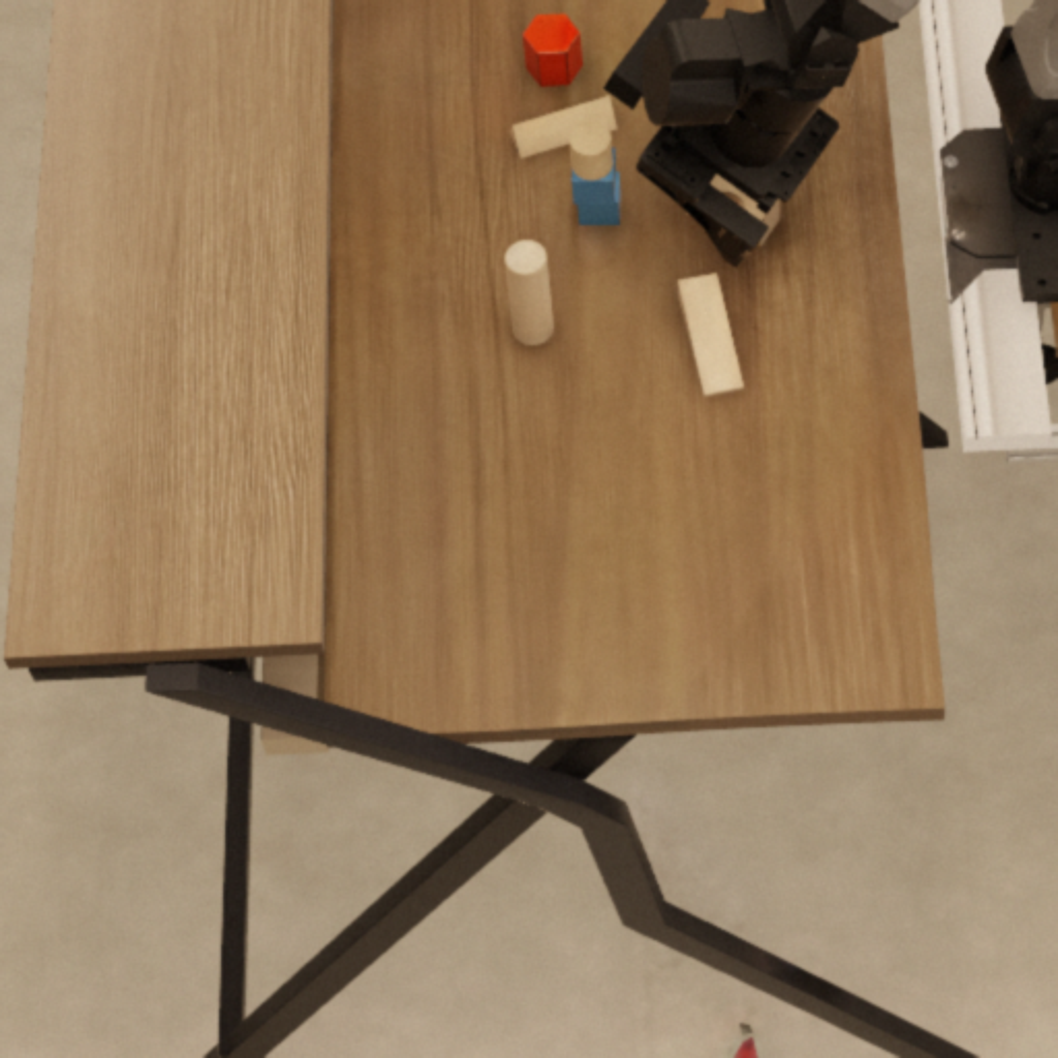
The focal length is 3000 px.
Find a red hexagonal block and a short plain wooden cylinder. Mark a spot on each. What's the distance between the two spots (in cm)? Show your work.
Red hexagonal block: at (542, 48), depth ≈ 222.1 cm
Short plain wooden cylinder: at (596, 139), depth ≈ 211.7 cm
Gap across the image ≈ 8.9 cm
Depth gap = 222.1 - 211.7 = 10.4 cm
Total distance = sqrt(gap across the image^2 + depth gap^2) = sqrt(8.9^2 + 10.4^2) = 13.7 cm
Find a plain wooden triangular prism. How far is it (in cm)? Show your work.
Pixel: (536, 141)
Edges: (514, 142), (613, 112)
Size in the image = sqrt((613 - 514)^2 + (142 - 112)^2) = 103 px
Physical size ≈ 7.7 cm
Distance from the camera = focal length * physical size / size in the image = 3000 * 7.7 / 103 = 224.3 cm
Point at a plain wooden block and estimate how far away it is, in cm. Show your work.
Pixel: (716, 352)
Edges: (690, 339), (729, 330)
Size in the image = sqrt((729 - 690)^2 + (339 - 330)^2) = 40 px
Physical size ≈ 2.8 cm
Distance from the camera = focal length * physical size / size in the image = 3000 * 2.8 / 40 = 210.0 cm
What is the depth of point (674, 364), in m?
2.124
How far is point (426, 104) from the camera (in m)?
2.253
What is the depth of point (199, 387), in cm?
198.1
